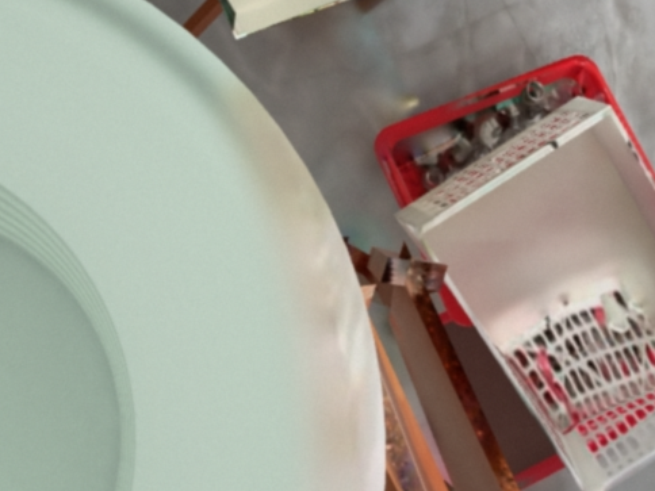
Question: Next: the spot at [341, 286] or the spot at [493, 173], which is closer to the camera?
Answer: the spot at [341, 286]

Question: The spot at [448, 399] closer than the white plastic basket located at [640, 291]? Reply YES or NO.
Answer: YES

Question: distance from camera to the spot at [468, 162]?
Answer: 1.65m

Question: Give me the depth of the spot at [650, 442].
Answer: 1.56m

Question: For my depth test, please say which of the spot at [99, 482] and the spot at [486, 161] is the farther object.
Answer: the spot at [486, 161]

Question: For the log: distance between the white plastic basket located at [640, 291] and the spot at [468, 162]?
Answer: 0.29m

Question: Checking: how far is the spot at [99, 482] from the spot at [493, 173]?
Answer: 0.83m

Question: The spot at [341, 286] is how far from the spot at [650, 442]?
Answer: 1.04m

